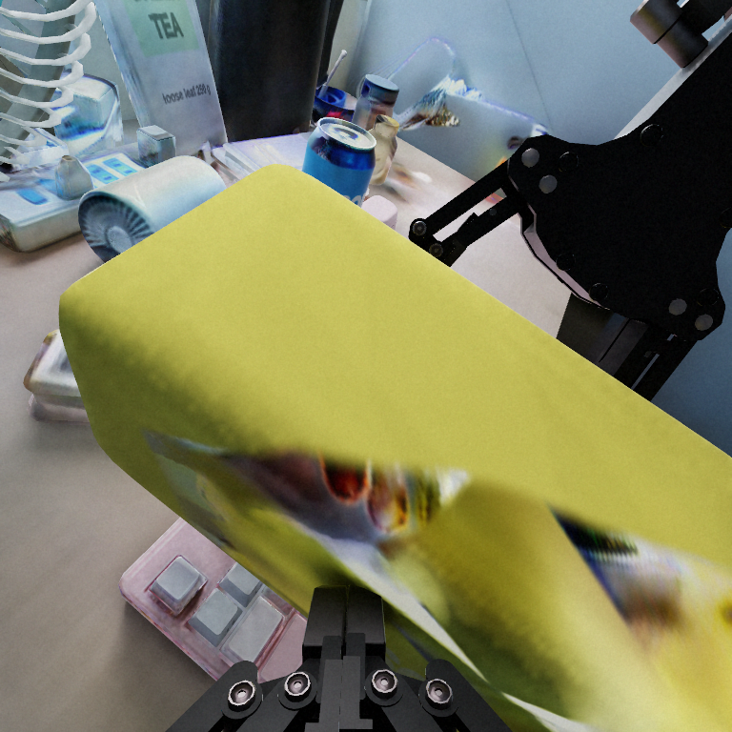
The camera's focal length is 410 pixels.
| lens-to-fan at 10,140 distance | 164 mm |
| Distance (point 105,388, the fan at 10,140) | 134 mm |
| dist point 184,400 to point 207,718 | 60 mm |
